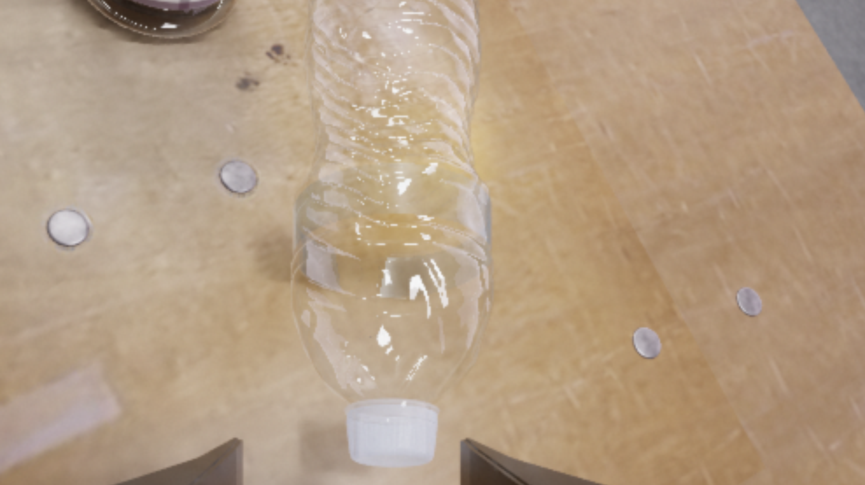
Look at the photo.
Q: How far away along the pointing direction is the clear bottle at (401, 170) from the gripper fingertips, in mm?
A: Approx. 32 millimetres.
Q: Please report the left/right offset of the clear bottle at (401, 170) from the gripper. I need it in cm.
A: Right: 1.6 centimetres.
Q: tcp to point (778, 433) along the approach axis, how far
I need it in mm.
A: Approx. 124 millimetres.
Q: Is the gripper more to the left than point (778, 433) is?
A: Yes.
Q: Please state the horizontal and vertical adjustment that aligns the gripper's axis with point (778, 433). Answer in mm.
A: Right: 183 millimetres, down: 12 millimetres.
